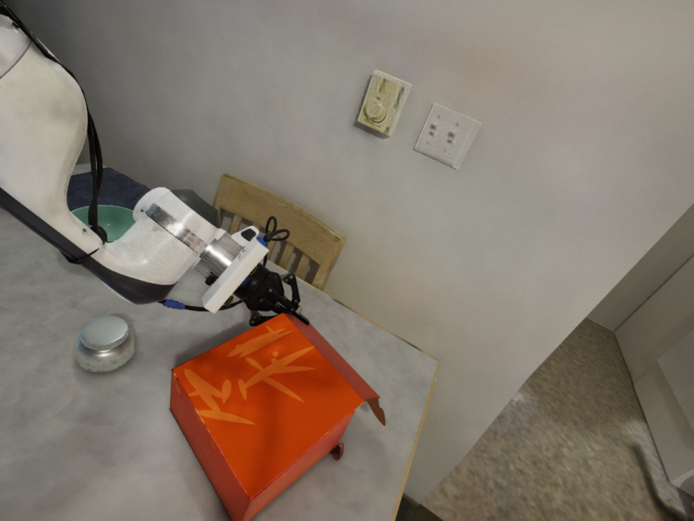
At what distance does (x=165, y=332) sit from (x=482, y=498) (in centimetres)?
142.4

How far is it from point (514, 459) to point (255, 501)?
1597mm

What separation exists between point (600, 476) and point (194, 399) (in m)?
2.06

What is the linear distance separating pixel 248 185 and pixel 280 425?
708 millimetres

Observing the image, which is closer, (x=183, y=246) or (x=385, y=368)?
(x=183, y=246)

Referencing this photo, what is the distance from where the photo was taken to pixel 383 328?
2.870 ft

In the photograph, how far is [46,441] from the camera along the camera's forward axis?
465 millimetres

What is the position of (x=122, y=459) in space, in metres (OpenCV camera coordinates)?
(-0.313, 0.277, 0.476)

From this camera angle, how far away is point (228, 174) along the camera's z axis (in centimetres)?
100.1

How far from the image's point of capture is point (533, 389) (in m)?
2.02

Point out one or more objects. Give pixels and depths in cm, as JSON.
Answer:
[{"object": "silver candle lid", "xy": [114, 331], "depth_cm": 56.1}, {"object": "orange cardboard box", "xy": [236, 427], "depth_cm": 45.5}, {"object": "silver candle jar", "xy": [85, 355], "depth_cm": 53.9}]

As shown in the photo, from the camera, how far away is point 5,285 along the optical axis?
63.6 centimetres

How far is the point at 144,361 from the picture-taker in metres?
0.60

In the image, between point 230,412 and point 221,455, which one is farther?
point 230,412

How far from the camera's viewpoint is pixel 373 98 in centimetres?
78.0

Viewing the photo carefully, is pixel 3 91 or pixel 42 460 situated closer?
pixel 3 91

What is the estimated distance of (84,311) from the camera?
2.114 ft

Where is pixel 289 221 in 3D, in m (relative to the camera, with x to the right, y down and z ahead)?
(-0.165, -0.111, 0.971)
